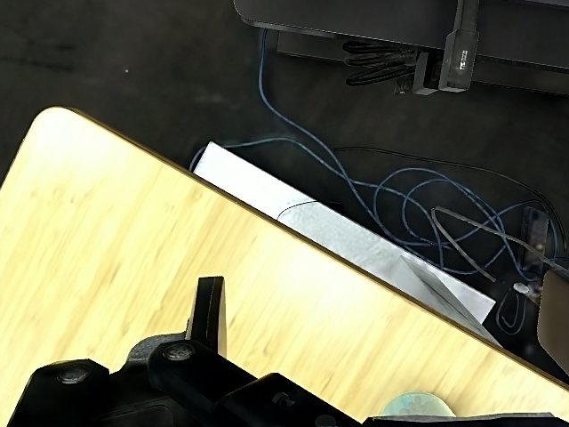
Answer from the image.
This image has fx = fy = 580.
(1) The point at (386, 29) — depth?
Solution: 45 cm
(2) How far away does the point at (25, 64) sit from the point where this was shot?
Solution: 119 cm
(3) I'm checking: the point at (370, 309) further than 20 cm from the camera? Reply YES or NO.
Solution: YES
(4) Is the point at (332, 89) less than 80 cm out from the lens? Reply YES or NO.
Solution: NO
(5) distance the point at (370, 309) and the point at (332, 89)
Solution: 83 cm
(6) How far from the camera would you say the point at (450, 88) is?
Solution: 42 cm
